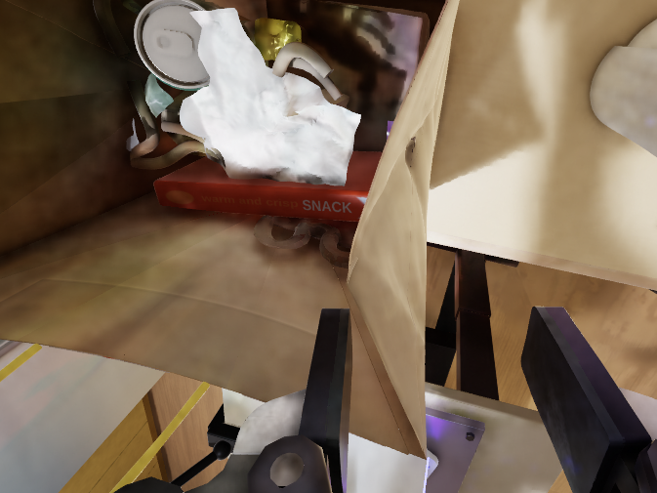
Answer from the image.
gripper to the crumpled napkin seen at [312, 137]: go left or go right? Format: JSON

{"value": "left"}

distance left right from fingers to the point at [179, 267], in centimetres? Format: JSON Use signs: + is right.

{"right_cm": -14.2}

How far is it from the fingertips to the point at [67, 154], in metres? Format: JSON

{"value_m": 0.298}

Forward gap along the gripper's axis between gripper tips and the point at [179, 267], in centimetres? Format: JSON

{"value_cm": 12.0}

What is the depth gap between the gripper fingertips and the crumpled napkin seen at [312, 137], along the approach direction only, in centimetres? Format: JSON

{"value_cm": 18.9}

